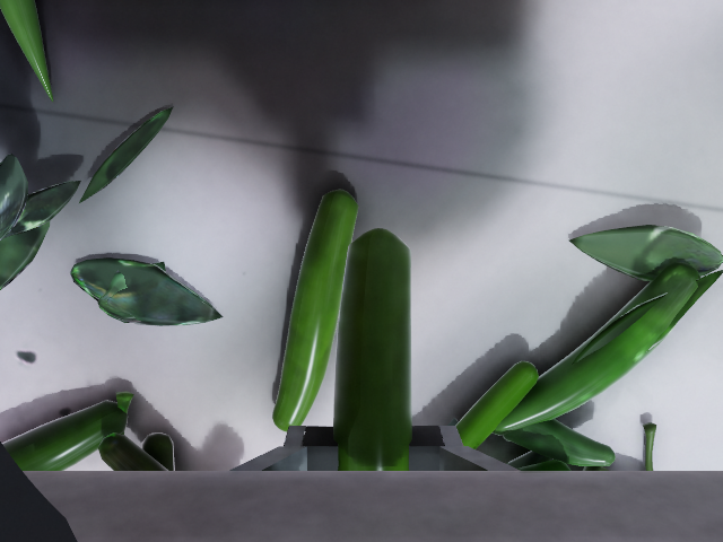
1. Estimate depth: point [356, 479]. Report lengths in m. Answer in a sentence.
The distance from the camera to point [356, 479] is 0.141 m.
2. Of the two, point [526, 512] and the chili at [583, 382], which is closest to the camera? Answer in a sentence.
When point [526, 512] and the chili at [583, 382] are compared by distance to the camera, the closer is point [526, 512].
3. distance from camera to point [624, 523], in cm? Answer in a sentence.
Seen from the camera, point [624, 523] lies at a depth of 12.5 cm.
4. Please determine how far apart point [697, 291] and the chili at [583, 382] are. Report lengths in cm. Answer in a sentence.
Point [697, 291] and the chili at [583, 382] are 6.3 cm apart.
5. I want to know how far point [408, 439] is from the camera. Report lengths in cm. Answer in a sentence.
In this image, the depth of point [408, 439] is roughly 18.0 cm.
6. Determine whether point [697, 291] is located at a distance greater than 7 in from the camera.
Yes
